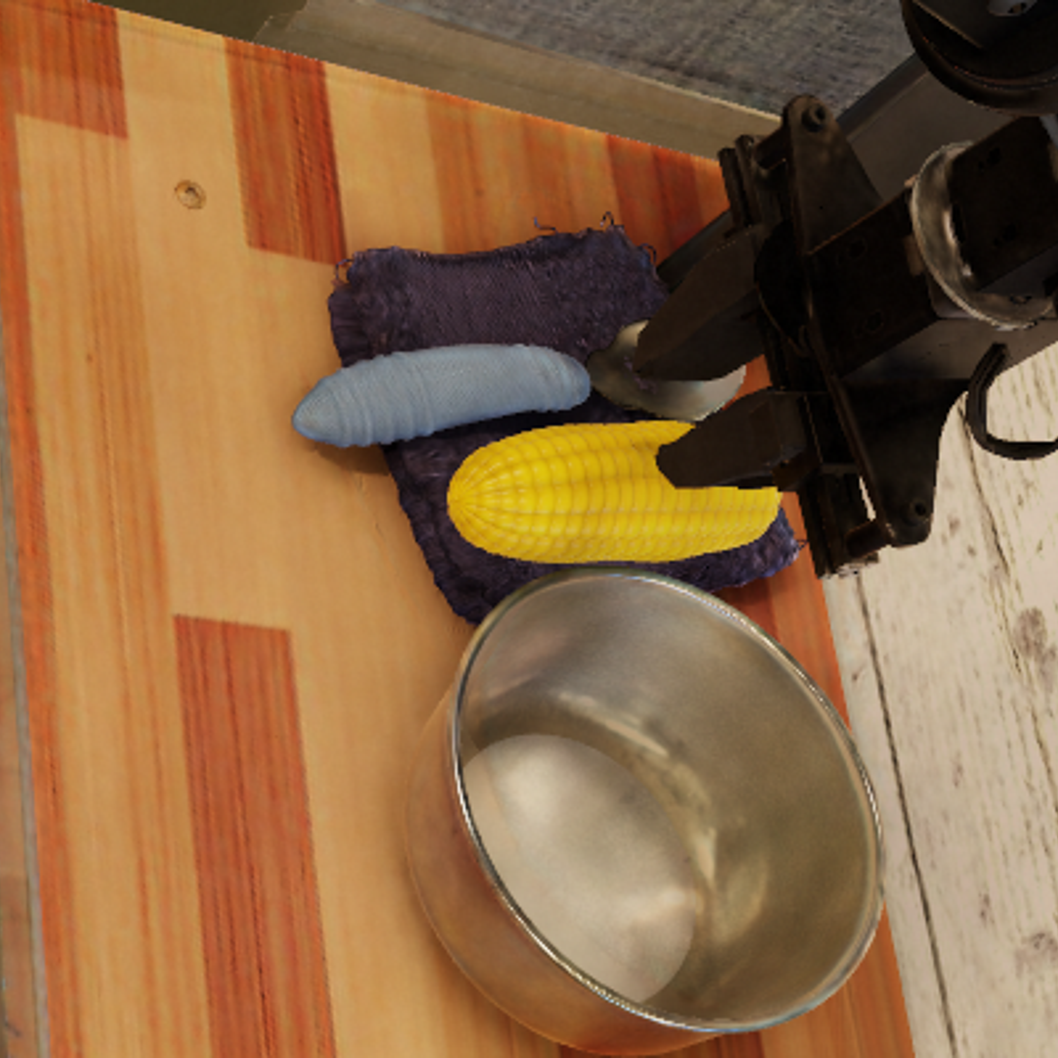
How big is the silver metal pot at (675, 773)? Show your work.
Actual span ~ 11.7 cm
Edges: (431, 714), (870, 941)
Span in the image = sqrt((870 - 431)**2 + (941 - 714)**2) = 494 px
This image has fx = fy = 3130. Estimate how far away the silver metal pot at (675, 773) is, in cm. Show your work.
Depth = focal length * actual span / span in the image = 3130 * 11.7 / 494 = 74.1 cm
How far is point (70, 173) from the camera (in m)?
0.757
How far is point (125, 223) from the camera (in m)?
0.759
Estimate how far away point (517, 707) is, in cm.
75.6
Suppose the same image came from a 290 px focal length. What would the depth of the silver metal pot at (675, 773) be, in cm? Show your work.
Depth = focal length * actual span / span in the image = 290 * 11.7 / 494 = 6.9 cm
